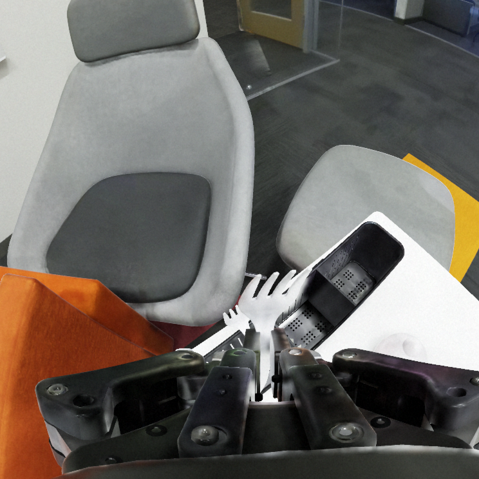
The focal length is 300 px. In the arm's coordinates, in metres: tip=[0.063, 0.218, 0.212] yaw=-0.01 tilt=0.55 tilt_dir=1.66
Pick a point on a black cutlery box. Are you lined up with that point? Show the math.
Black cutlery box: pixel (370, 258)
Going straight down, the gripper lands at: (271, 380)
Gap right in the picture ≈ 0.135 m
Gap up in the picture ≈ 0.144 m
Picture right, in the arm's axes = (cos(yaw), sin(yaw)) = (cos(-0.01), sin(-0.01)) = (1.000, -0.010)
Picture up, in the arm's axes = (-sin(yaw), cos(yaw)) = (0.010, 1.000)
Move = gap right × picture right + gap up × picture up = 0.135 × (1.000, -0.010) + 0.144 × (0.010, 1.000) = (0.136, 0.143) m
Goal = tip + move = (0.063, 0.218) + (0.136, 0.143) = (0.199, 0.361) m
Distance to move = √(0.136² + 0.143²) = 0.197 m
Lined up (within 0.02 m)? 0.197 ≥ 0.02, so no
